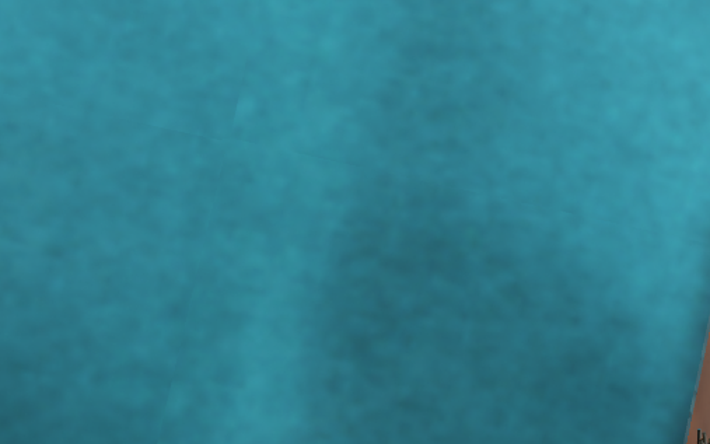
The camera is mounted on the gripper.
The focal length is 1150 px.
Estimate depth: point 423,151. approximately 17 centimetres
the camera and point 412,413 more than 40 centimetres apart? no
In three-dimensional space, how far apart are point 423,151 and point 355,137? approximately 1 centimetre
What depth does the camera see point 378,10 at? approximately 17 centimetres
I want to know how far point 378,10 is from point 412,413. approximately 6 centimetres
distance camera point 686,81 approximately 17 centimetres
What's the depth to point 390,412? approximately 17 centimetres
